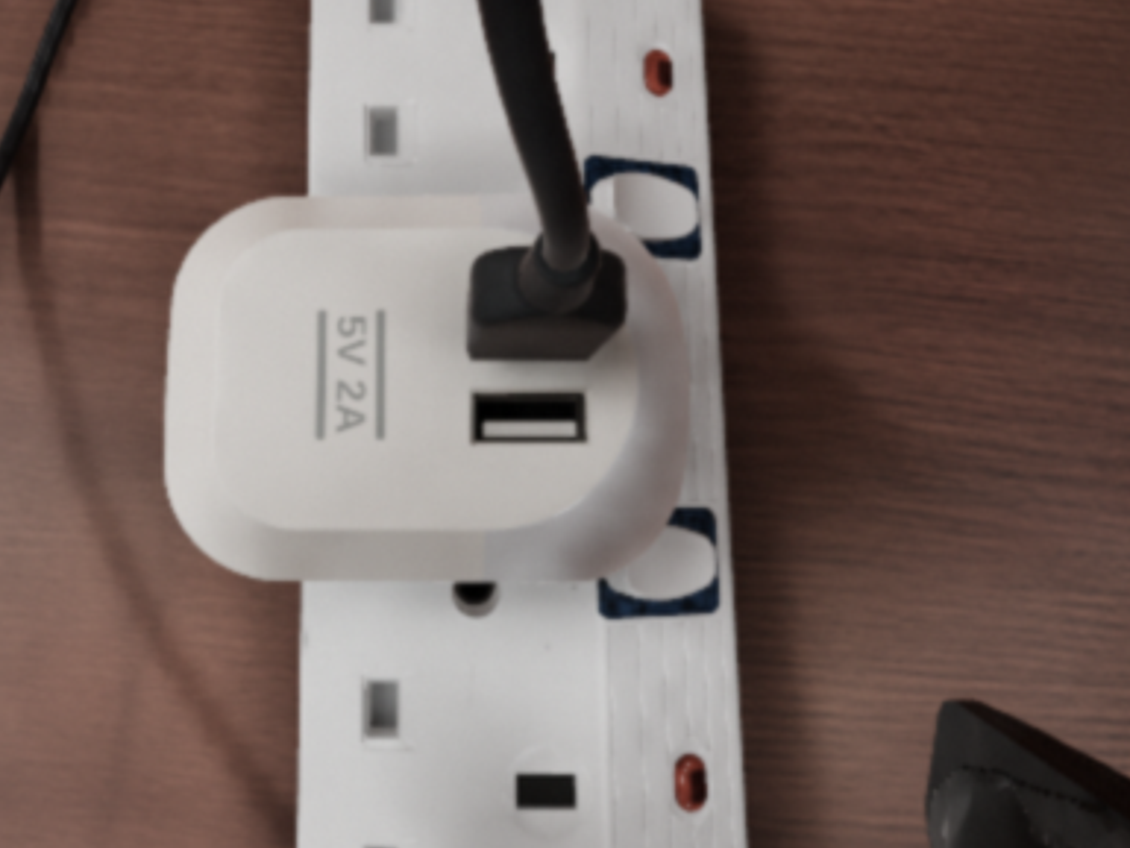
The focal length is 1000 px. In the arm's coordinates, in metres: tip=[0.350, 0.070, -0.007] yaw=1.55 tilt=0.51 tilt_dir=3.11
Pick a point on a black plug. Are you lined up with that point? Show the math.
Black plug: pixel (526, 315)
Going straight down, the gripper lands at: (433, 663)
Offset right in the picture: about 0.009 m
Offset up in the picture: about 0.040 m
Picture right, in the arm's axes = (cos(yaw), sin(yaw)) = (cos(1.55), sin(1.55)) = (0.021, 1.000)
Picture up, in the arm's axes = (-sin(yaw), cos(yaw)) = (-1.000, 0.021)
Move = offset right * picture right + offset up * picture up = 0.009 * (0.021, 1.000) + 0.040 * (-1.000, 0.021) = (-0.040, 0.010) m
Goal = tip + move = (0.350, 0.070) + (-0.040, 0.010) = (0.310, 0.080) m
Distance to move = sqrt((-0.040)^2 + 0.010^2) = 0.041 m
Lined up (within 0.02 m)? 0.041 >= 0.02, so no
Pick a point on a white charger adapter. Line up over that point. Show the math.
White charger adapter: pixel (300, 432)
Going straight down, the gripper lands at: (433, 663)
Offset right in the picture: about -0.015 m
Offset up in the picture: about 0.032 m
Picture right, in the arm's axes = (cos(yaw), sin(yaw)) = (cos(1.55), sin(1.55)) = (0.021, 1.000)
Picture up, in the arm's axes = (-sin(yaw), cos(yaw)) = (-1.000, 0.021)
Move = offset right * picture right + offset up * picture up = -0.015 * (0.021, 1.000) + 0.032 * (-1.000, 0.021) = (-0.032, -0.014) m
Goal = tip + move = (0.350, 0.070) + (-0.032, -0.014) = (0.318, 0.056) m
Distance to move = sqrt((-0.032)^2 + (-0.014)^2) = 0.035 m
Lined up already (within 0.02 m)? 0.035 >= 0.02, so no
